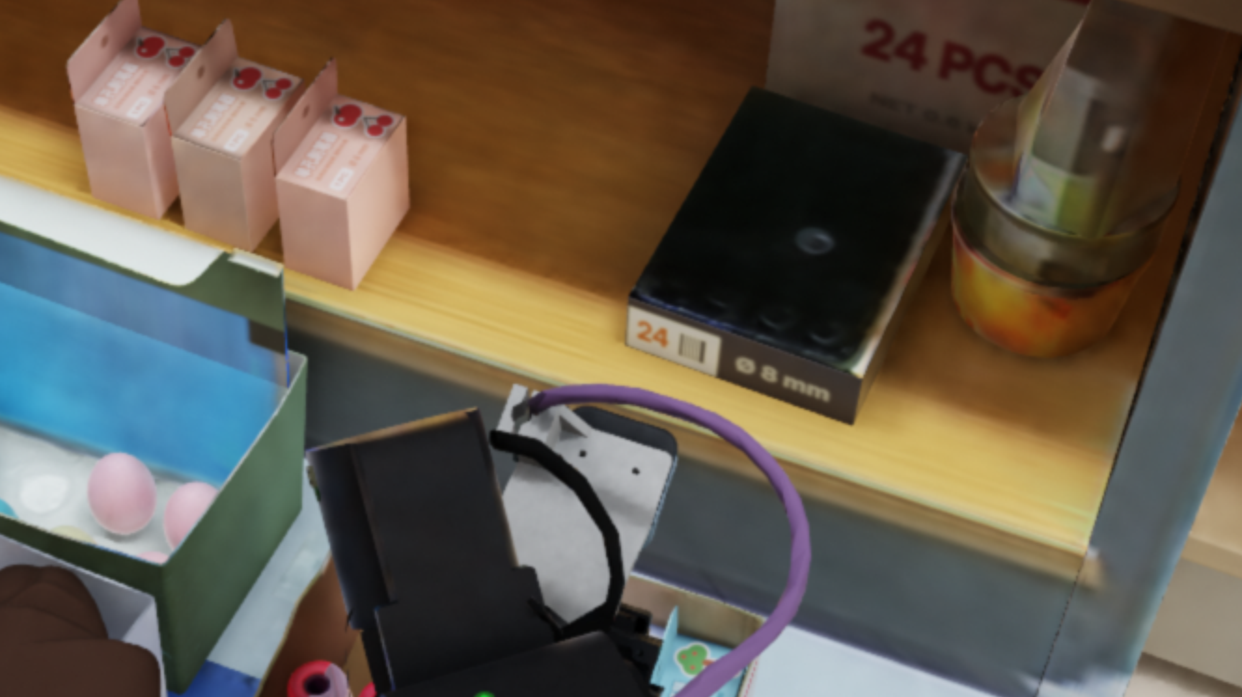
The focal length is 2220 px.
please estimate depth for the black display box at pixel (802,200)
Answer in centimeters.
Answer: Seen from the camera, the black display box at pixel (802,200) lies at a depth of 96.7 centimeters.
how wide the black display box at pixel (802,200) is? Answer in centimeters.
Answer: To fit around the black display box at pixel (802,200), the fingers should spread 10.8 centimeters.
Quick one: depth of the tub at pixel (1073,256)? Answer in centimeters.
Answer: The tub at pixel (1073,256) appears at a camera distance of 90.2 centimeters.
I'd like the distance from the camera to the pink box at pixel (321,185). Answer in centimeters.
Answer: The pink box at pixel (321,185) lies at roughly 91.9 centimeters from the camera.
